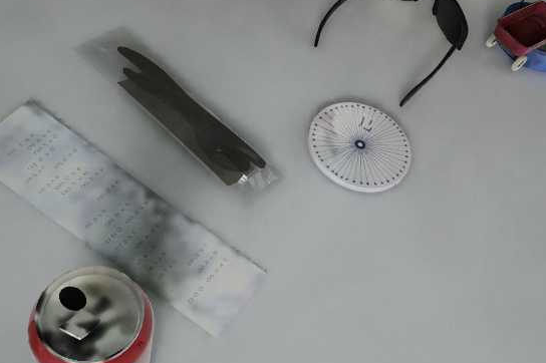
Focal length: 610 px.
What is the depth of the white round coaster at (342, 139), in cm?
58.7
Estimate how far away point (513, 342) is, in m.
0.53
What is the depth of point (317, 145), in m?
0.57
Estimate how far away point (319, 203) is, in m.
0.55
